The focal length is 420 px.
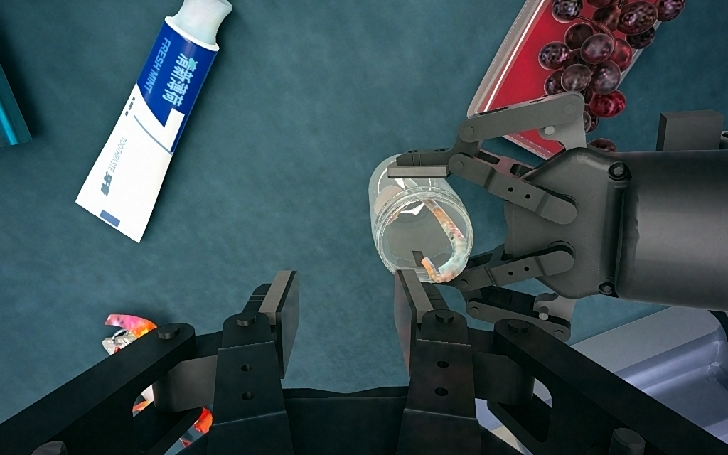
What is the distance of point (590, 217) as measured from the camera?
210mm

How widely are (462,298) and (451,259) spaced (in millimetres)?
156

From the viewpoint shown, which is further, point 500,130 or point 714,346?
point 714,346

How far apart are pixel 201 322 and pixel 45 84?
0.220m

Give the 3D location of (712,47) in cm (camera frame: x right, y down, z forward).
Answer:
(25.2, -13.0, 30.4)

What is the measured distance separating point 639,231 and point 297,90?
235 millimetres

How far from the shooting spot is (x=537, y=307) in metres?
0.247

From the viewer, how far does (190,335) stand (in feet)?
0.348

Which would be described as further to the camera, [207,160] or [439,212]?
[207,160]

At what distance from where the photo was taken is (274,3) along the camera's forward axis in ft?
0.950

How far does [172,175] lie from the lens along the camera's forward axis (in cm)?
33.1

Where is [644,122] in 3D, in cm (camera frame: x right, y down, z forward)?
(21.5, -8.0, 32.2)

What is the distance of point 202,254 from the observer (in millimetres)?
355

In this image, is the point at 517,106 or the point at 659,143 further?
the point at 659,143

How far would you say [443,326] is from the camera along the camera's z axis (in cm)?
11.2

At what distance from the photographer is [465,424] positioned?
0.217ft

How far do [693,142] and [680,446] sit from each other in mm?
222
